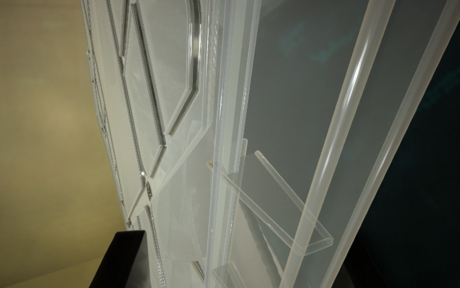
Q1. What distance along the pointing axis separates the jaws from pixel x=436, y=131?
A1. 0.009 m

Q2. State whether pixel x=412, y=131 appears left or right of the gripper.
A2. right

Q3. How much further along its pointing direction must the tool tip go to reach the level of pixel x=442, y=85?
A3. 0.019 m

Q4. Should the end effector go left or right so it's aligned with pixel x=442, y=85?
A4. right

Q5. Please state the horizontal and vertical adjustment that aligns the gripper's axis with pixel x=436, y=131.
A5. right 0.051 m and up 0.033 m

